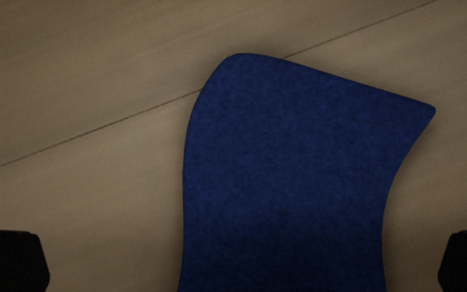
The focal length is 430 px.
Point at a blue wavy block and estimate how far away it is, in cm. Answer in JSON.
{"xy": [276, 192], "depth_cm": 13.8}
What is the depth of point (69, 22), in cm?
16.9
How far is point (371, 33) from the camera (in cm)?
15.9
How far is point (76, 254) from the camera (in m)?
0.16
